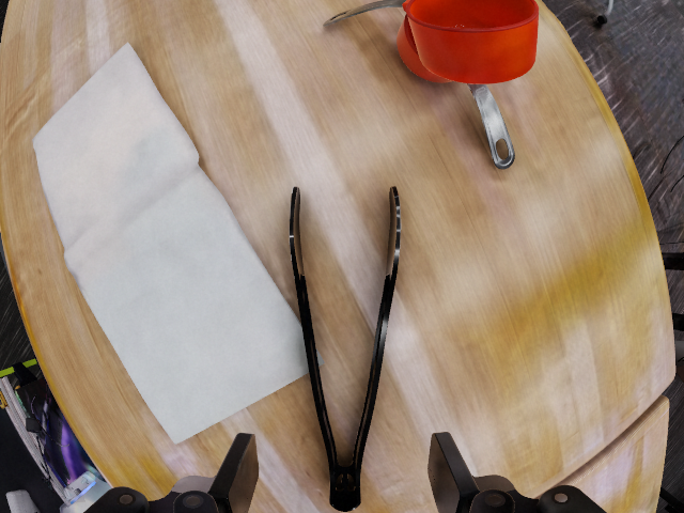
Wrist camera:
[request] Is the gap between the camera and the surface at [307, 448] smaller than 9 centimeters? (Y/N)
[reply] N
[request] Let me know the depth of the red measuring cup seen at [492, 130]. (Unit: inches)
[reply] Looks like 7.5 inches.
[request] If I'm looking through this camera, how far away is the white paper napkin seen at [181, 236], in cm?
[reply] It's roughly 20.5 centimeters from the lens.
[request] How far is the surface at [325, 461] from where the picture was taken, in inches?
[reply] It's 8.3 inches away.
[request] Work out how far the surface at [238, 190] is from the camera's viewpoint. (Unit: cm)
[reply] The camera is 20.7 centimeters from the surface at [238, 190].
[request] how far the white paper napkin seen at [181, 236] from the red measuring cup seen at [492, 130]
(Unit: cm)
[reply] My estimate is 22.1 centimeters.
